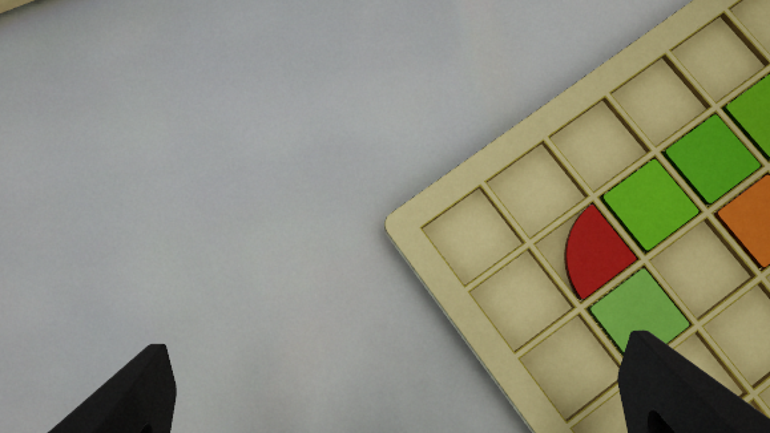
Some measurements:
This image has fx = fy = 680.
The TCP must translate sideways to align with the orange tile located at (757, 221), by 13.3 centimeters right.
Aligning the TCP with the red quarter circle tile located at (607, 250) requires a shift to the right.
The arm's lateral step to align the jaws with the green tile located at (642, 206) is 9.2 centimeters right.
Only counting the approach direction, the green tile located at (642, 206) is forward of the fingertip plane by 10.9 centimeters.
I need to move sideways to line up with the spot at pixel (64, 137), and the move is 12.4 centimeters left.
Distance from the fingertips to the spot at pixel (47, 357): 16.6 centimeters.
